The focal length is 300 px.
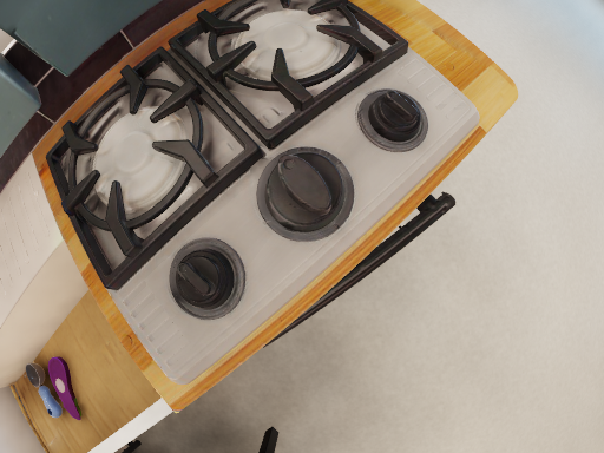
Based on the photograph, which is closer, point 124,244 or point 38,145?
point 124,244

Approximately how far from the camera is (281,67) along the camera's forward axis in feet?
0.585

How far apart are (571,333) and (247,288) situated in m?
1.033

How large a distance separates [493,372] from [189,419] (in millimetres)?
818

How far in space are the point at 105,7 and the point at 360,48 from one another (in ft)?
0.616

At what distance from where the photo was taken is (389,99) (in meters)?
0.170

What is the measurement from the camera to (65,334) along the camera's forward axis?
0.911ft

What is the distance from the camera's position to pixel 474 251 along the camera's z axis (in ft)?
2.309

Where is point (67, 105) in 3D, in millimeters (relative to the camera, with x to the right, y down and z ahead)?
(-222, -115, 213)

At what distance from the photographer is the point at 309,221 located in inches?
6.58

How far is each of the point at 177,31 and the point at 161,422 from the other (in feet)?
2.856

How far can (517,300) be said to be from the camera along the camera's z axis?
67.5 cm

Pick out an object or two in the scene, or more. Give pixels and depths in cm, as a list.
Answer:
- purple utensil [64,388]: 25.5 cm
- knob [302,190]: 16.0 cm

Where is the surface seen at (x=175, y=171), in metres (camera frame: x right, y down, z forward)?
(-0.083, -0.036, 0.185)

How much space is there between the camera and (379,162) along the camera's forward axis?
0.185 m

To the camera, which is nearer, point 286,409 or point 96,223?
point 96,223

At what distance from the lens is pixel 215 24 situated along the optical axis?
0.620 feet

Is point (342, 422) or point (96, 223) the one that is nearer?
point (96, 223)
